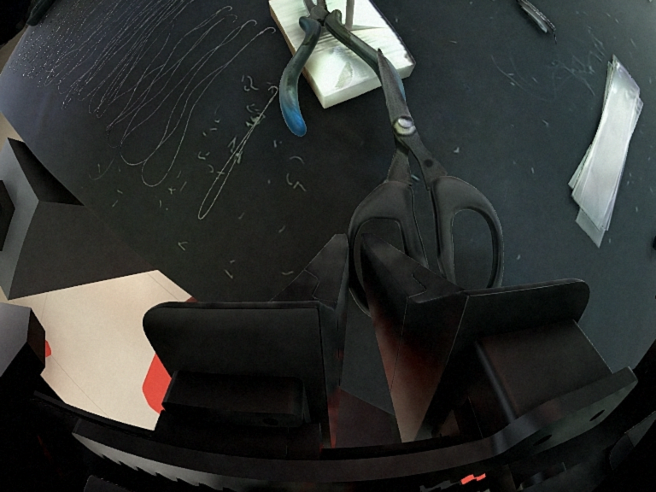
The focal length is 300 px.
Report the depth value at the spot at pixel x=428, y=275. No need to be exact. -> Approximately 7 cm
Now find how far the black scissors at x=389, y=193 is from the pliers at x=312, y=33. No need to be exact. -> Approximately 13 cm
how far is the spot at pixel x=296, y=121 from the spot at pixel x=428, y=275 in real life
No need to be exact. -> Approximately 12 cm
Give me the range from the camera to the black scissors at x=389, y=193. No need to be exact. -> Approximately 11 cm
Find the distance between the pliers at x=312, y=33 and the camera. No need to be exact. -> Approximately 15 cm
